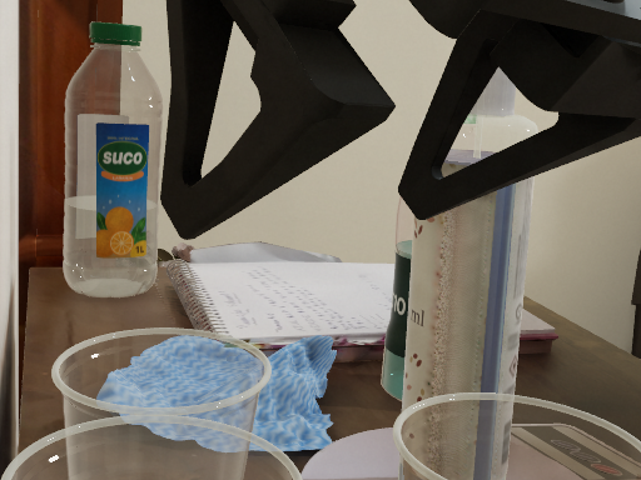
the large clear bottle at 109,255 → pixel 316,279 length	18.2 centimeters
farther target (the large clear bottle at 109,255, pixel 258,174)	The large clear bottle at 109,255
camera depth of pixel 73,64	94.6 centimeters
